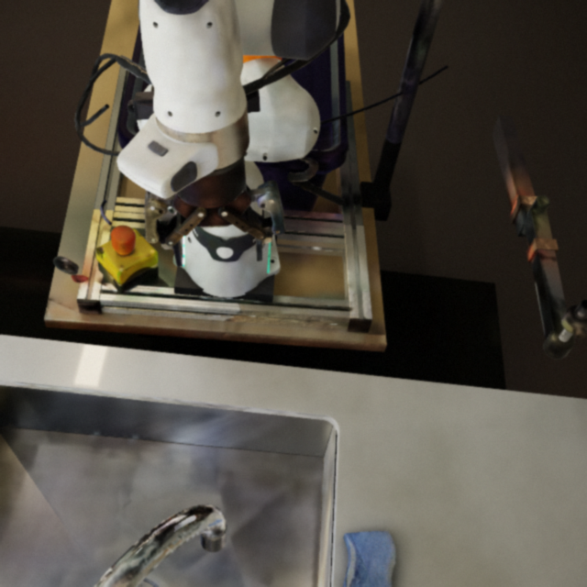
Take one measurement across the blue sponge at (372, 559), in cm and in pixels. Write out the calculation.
Real span ≈ 6.5 cm
Edges: (348, 559), (395, 559)
Span in pixels = 395 - 348 = 47 px
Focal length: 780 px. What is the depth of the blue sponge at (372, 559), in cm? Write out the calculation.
Distance from the camera = focal length * real span / span in pixels = 780 * 6.5 / 47 = 107.9 cm
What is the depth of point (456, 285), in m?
2.488
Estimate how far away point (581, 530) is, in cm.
113.5
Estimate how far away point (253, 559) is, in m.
1.232
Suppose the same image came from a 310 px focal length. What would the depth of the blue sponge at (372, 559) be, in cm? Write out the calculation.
Distance from the camera = focal length * real span / span in pixels = 310 * 6.5 / 47 = 42.9 cm
